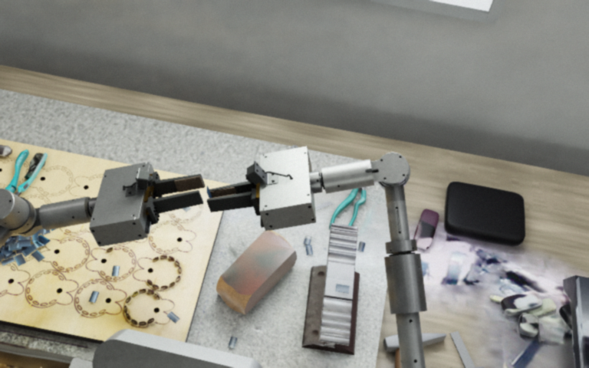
- Tell me how far it is between the purple rounded block seen at column 427, row 221 and the teal handled pliers seen at column 36, row 168.
- Around 0.86 m, point to point.
- distance from camera to the surface at column 144, row 16?
- It's about 1.75 m away.
- Give me the range from the camera to the teal handled pliers seen at column 36, row 168.
- Approximately 1.52 m.
